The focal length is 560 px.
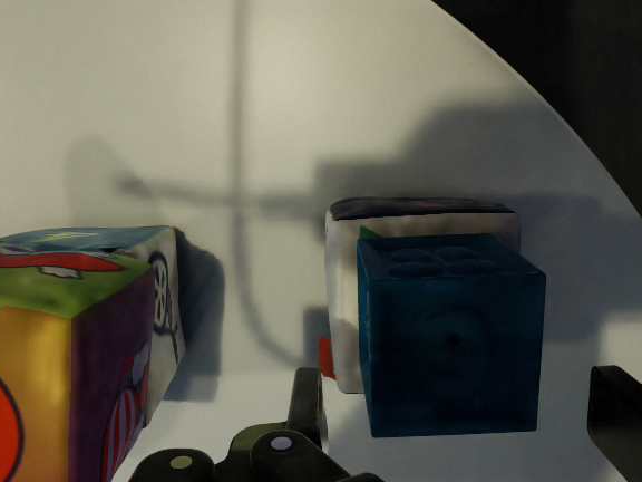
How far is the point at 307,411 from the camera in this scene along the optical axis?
0.126 metres

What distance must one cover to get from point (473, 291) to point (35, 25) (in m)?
0.255

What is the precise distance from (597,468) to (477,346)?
21.7cm

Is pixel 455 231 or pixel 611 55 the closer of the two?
pixel 455 231

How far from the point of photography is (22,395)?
0.511 ft

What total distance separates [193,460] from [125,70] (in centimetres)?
23.7

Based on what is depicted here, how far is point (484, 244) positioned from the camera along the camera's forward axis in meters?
0.213

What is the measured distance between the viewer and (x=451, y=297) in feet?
0.571

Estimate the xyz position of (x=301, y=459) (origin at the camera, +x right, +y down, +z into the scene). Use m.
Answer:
(-0.004, 0.040, 0.104)

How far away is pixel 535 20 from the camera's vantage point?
0.977m

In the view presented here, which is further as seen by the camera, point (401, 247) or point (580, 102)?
point (580, 102)

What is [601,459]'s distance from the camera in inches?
12.96

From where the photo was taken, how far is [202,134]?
295 mm

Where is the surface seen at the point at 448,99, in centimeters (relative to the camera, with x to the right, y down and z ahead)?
(6.6, -7.3, 29.0)

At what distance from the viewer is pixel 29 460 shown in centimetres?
16.0

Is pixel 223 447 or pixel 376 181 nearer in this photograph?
pixel 376 181

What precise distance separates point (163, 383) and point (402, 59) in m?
0.198

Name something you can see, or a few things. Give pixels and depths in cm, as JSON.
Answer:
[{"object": "teal block", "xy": [486, 302], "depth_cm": 17.5}]
